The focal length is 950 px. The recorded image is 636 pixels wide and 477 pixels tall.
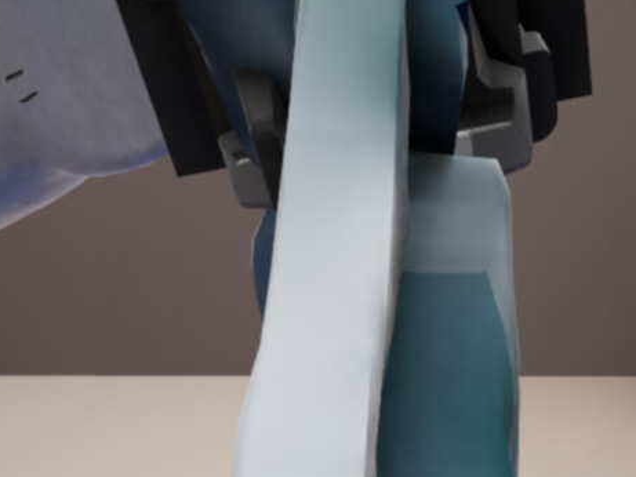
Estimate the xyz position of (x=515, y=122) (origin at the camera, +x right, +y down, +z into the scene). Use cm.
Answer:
(4.0, -2.3, 19.2)

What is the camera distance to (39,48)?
369 mm

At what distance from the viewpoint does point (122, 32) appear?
34.6 cm

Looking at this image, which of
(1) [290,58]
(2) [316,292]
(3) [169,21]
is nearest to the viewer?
(2) [316,292]

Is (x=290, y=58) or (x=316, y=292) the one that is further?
(x=290, y=58)

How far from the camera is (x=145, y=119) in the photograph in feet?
1.185

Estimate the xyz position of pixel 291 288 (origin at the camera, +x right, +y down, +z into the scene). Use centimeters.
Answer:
(-0.2, 0.4, 8.4)

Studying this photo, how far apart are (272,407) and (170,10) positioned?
0.528 ft

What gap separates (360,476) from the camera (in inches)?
2.94

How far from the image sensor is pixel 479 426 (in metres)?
0.091

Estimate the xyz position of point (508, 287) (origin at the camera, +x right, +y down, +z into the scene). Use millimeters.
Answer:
(21, 5, 105)

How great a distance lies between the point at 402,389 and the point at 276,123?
53 millimetres

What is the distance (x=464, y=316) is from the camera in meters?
0.101

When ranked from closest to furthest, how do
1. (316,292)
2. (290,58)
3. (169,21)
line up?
(316,292), (290,58), (169,21)

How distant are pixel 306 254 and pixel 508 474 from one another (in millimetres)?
28

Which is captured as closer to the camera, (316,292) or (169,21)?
(316,292)

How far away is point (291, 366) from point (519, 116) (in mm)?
128

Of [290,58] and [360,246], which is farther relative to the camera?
[290,58]

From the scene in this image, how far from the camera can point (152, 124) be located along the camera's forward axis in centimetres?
36.1

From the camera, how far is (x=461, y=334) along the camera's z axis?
99 mm

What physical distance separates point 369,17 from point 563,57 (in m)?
0.138

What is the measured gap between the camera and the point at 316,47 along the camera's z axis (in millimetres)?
95
